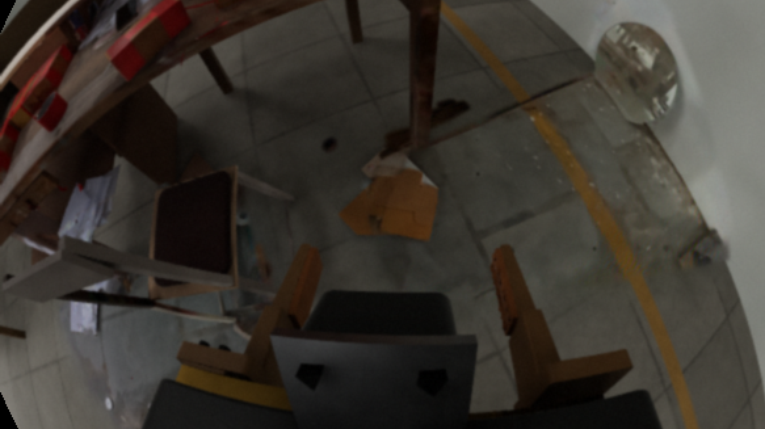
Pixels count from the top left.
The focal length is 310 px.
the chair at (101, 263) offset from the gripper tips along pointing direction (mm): 66
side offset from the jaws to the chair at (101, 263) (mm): left 390
